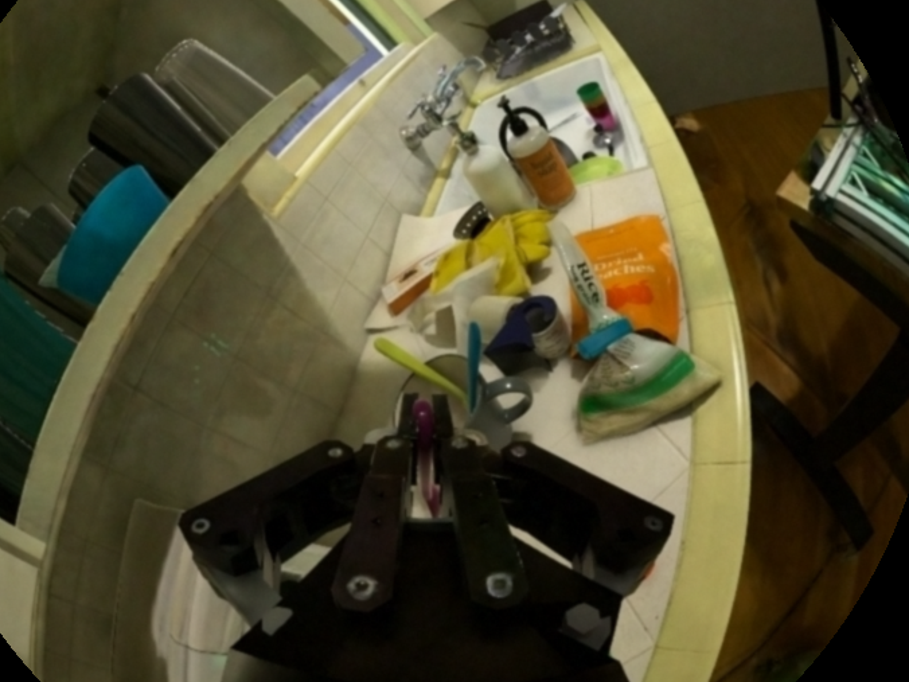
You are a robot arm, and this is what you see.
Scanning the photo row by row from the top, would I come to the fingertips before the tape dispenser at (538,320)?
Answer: No.
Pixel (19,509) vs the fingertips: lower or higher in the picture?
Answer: Lower.
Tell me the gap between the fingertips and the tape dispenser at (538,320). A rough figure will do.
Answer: 28 cm.
